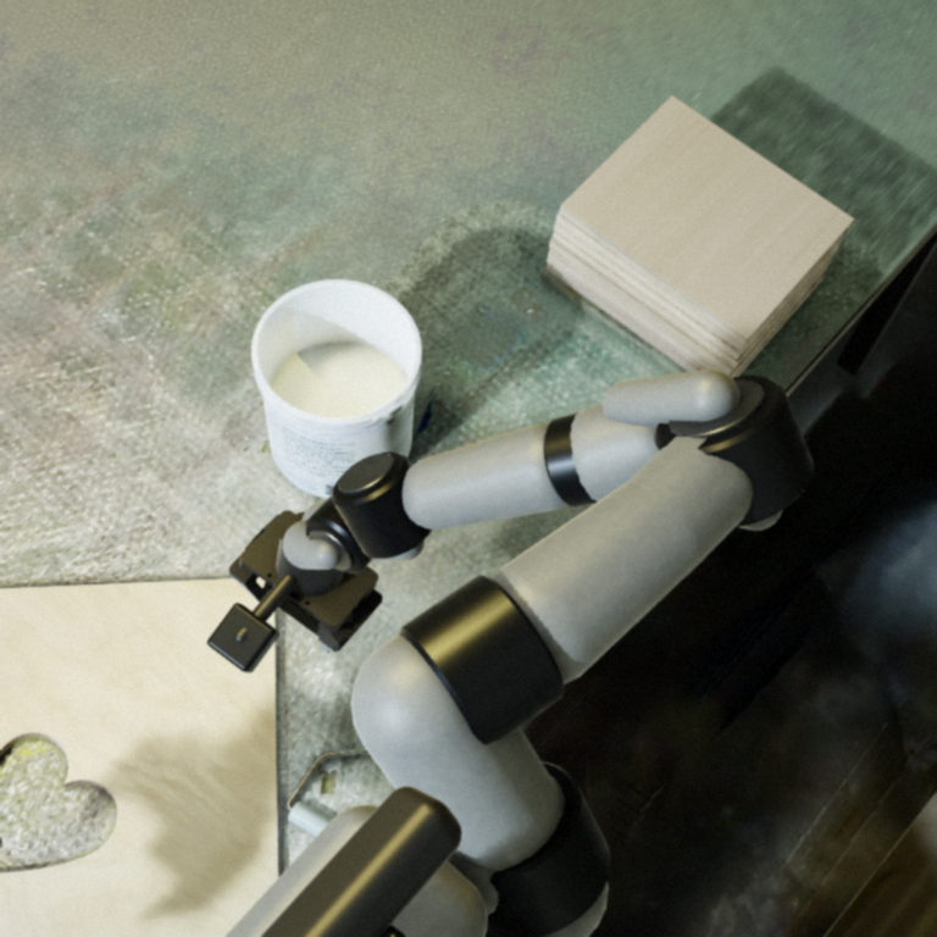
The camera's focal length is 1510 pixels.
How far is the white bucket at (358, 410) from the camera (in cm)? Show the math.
Actual size ≈ 15.2 cm
Edges: (263, 403), (420, 367)
Size in the image = √((420 − 263)² + (403 − 367)²) = 161 px
Distance from the camera = focal length × actual size ÷ size in the image = 1510 × 15.2 ÷ 161 = 142.6 cm
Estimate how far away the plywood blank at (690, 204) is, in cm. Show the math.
Actual size ≈ 24.3 cm
Edges: (616, 151), (800, 283)
Size in the image = √((800 − 616)² + (283 − 151)²) = 226 px
Distance from the camera = focal length × actual size ÷ size in the image = 1510 × 24.3 ÷ 226 = 162.4 cm
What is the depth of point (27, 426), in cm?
158.4
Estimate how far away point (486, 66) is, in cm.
183.2
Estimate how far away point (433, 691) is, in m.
0.846
